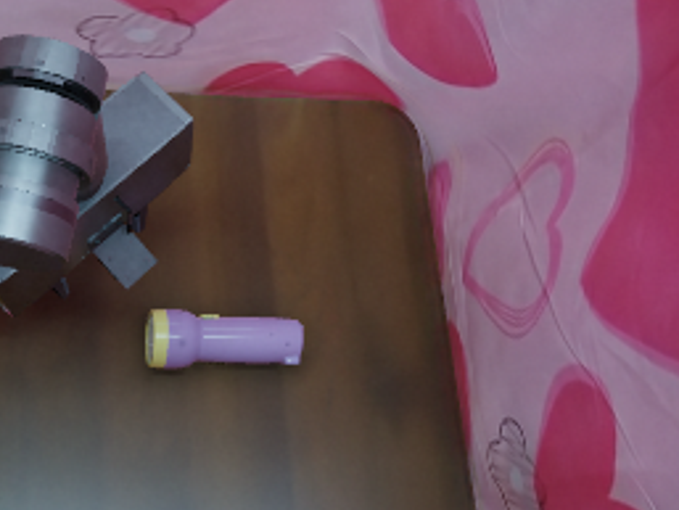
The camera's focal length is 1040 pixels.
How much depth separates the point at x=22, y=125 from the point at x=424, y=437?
40.8cm

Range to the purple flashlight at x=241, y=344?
81.7cm

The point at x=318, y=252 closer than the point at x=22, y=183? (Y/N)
N

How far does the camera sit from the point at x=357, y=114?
96.2cm

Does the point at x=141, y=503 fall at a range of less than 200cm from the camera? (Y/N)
Y

